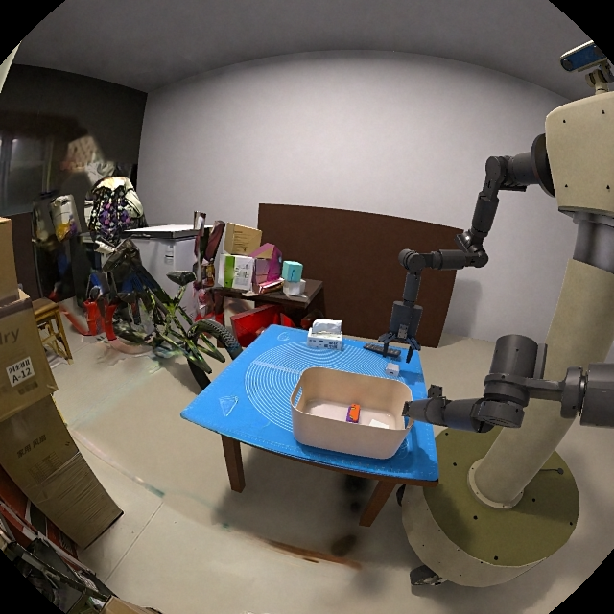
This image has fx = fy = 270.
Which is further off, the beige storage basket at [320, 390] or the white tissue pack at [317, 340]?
white tissue pack
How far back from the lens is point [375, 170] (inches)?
83.9
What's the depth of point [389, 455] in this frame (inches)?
21.1
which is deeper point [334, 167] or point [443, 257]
point [334, 167]
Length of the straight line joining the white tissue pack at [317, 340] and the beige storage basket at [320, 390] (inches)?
12.8
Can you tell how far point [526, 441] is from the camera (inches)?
15.4
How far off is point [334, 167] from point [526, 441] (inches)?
95.5
